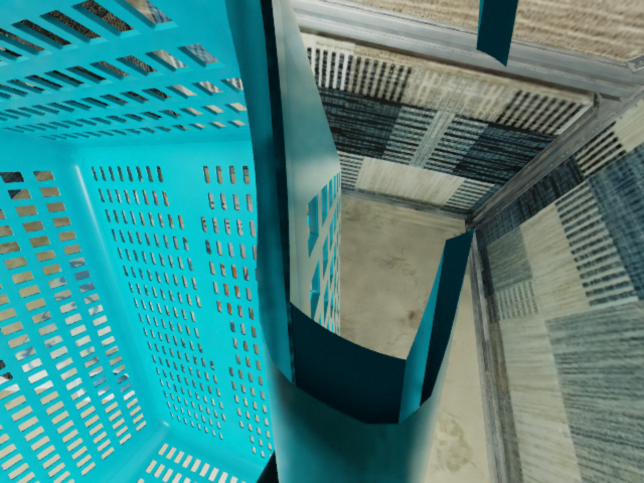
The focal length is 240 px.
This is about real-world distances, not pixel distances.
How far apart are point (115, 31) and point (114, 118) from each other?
7.3 centimetres

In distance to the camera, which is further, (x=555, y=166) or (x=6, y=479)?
(x=555, y=166)

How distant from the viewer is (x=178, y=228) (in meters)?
0.16

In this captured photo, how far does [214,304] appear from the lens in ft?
0.56

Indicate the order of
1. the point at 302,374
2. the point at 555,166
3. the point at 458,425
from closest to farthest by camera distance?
1. the point at 302,374
2. the point at 458,425
3. the point at 555,166

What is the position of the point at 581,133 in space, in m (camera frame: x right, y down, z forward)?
(0.444, -0.186, 0.414)

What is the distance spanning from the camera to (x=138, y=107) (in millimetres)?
91

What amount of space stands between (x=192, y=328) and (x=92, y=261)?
9.4 centimetres

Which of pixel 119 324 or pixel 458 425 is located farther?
pixel 458 425

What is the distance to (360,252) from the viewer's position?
581mm

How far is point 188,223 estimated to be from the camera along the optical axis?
0.15 meters

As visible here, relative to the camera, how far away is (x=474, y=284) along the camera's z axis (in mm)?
619

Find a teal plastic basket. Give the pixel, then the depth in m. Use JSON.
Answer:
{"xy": [328, 400], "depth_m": 0.019}

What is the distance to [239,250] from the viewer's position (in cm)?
14.8

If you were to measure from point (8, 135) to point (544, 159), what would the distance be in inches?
27.86

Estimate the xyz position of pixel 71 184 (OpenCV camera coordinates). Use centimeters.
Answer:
(-17.8, -4.1, 17.2)

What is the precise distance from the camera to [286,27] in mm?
18

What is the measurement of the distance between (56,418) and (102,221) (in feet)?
1.49
